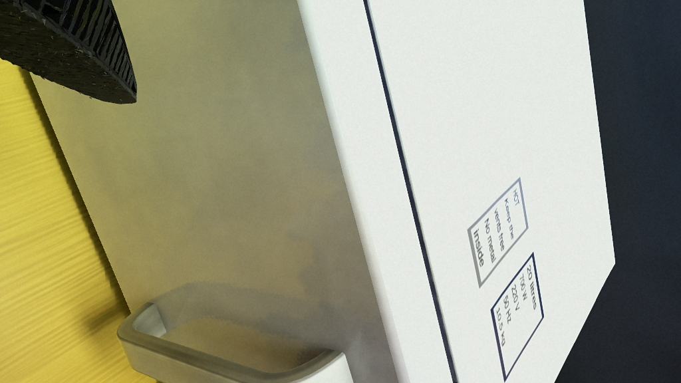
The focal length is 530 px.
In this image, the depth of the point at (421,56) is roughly 22cm.
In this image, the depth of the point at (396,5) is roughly 21cm.
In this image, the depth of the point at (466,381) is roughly 25cm.
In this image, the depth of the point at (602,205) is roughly 42cm.
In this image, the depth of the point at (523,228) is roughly 30cm.
